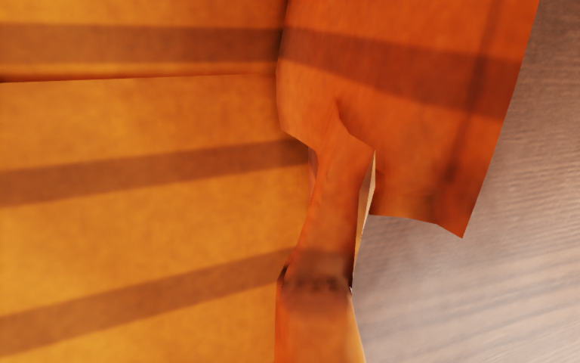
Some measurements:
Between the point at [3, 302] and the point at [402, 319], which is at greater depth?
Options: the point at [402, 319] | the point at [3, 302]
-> the point at [402, 319]
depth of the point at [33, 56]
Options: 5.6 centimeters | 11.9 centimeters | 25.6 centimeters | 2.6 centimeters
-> 11.9 centimeters
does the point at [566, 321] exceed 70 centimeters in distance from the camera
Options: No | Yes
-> No
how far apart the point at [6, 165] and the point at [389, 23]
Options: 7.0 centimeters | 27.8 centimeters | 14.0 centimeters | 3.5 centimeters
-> 7.0 centimeters
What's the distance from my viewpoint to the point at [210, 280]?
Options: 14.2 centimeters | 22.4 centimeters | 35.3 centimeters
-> 14.2 centimeters
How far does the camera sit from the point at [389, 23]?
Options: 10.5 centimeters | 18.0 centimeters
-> 10.5 centimeters
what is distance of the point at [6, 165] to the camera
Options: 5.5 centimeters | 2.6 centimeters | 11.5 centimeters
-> 11.5 centimeters
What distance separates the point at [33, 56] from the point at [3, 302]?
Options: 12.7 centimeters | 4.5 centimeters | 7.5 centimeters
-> 4.5 centimeters
